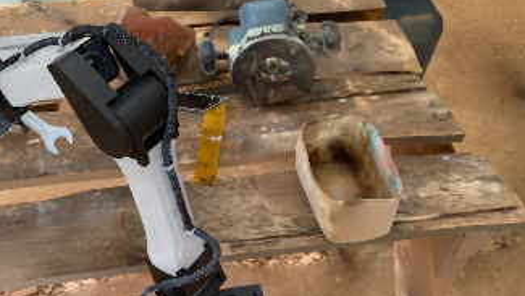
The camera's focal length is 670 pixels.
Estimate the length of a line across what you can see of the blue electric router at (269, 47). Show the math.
Real size ≈ 18.8 cm
Edge pixels: (240, 21), (310, 84)
Size in the image = √((310 - 240)² + (84 - 21)²) = 94 px
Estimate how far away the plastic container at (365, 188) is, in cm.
107.0
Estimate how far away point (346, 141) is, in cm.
116.1
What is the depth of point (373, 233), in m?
1.058
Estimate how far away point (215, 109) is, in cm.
124.9
